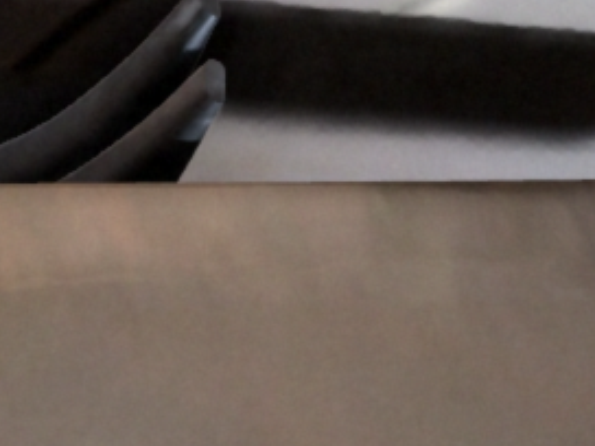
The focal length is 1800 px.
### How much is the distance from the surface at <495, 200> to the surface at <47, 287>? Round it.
6 cm

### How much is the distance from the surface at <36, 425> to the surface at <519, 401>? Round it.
6 cm

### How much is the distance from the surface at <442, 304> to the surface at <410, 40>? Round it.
5 cm

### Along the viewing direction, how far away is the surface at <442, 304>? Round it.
22 cm

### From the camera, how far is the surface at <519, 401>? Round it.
22 cm

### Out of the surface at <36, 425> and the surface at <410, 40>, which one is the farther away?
the surface at <410, 40>

